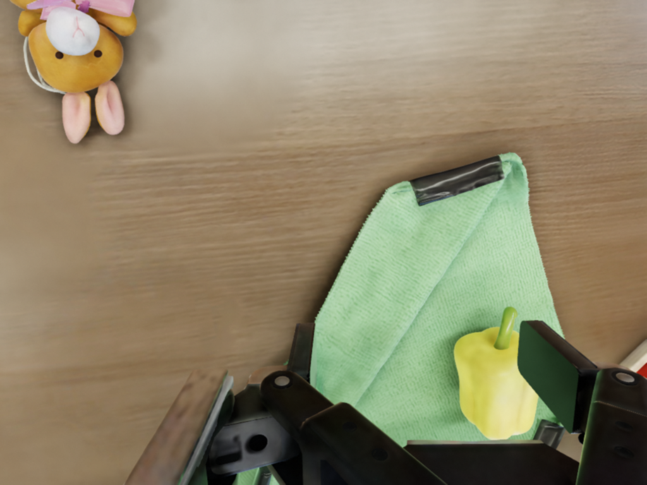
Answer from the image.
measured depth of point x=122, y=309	0.22 meters.
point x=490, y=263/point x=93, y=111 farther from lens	Point x=490, y=263.
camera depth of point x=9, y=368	0.22 meters.
